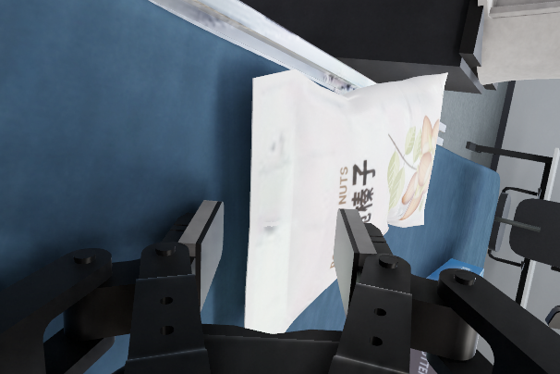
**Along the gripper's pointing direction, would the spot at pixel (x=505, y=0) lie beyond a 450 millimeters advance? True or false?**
False

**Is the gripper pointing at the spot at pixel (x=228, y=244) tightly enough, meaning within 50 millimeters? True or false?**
True

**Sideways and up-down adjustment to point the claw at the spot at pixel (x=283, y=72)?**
Right 1 millimeter, then up 56 millimeters

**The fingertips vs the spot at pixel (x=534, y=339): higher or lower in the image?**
Higher

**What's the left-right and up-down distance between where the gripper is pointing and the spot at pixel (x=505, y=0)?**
Right 214 millimeters, then up 108 millimeters

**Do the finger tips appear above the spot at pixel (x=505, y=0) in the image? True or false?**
False

